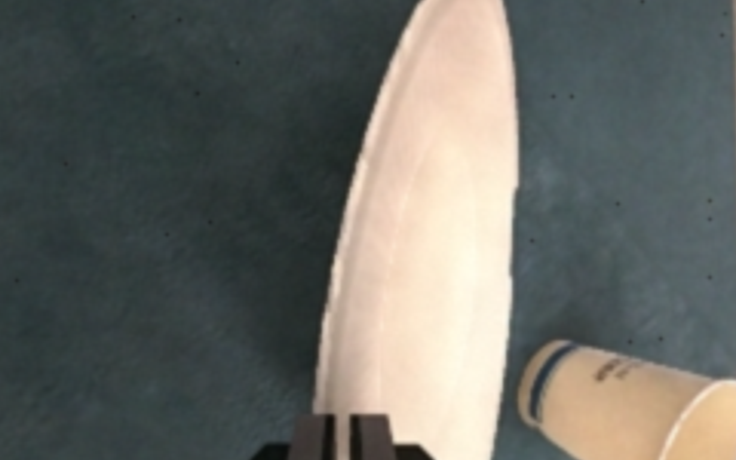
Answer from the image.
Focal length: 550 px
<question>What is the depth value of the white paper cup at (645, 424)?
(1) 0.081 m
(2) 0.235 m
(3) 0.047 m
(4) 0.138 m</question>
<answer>2</answer>
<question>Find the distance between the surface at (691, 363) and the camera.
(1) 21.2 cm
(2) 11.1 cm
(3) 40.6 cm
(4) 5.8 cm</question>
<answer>3</answer>
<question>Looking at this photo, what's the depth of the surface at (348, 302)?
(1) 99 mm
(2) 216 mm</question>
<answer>1</answer>
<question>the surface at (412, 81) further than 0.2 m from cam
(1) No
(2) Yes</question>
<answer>1</answer>
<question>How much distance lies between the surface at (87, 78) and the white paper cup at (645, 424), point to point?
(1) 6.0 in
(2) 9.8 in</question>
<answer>2</answer>
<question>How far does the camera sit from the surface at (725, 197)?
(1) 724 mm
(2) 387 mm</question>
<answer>2</answer>
